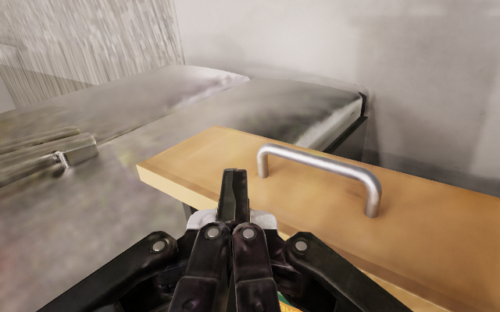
How far forward along the approach axis does pixel [326, 163] sit relative to the gripper's fingertips? Report lengths in cm. A rough figure will do.

5

For alignment with pixel [326, 163], what lateral step should the arm take? Report lengths in cm. A rough figure will do. Count right as positive.

+6

Distance between end-effector fingertips and pixel [423, 223]? Report lengths in cm. A rough figure will do.

13

